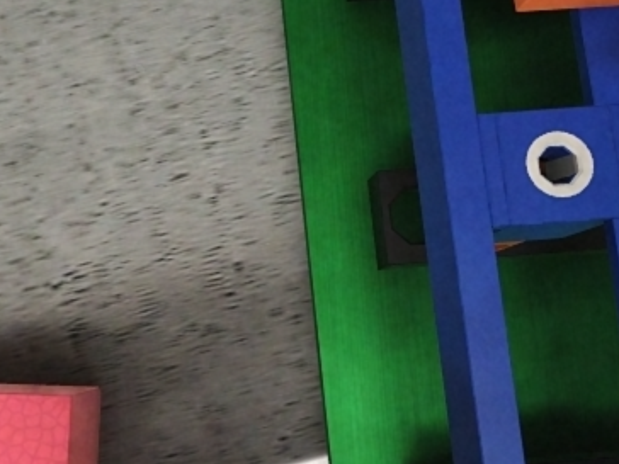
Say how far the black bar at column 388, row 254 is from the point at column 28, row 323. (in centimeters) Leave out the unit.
10.8

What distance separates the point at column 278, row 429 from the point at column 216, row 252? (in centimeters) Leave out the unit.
5.6

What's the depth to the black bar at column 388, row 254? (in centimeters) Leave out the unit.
21.0

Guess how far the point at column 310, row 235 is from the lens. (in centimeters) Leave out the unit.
21.7

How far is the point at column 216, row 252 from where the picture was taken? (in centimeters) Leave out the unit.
21.5

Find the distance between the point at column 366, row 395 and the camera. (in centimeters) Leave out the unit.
21.1

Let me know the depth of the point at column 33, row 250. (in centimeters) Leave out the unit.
20.5

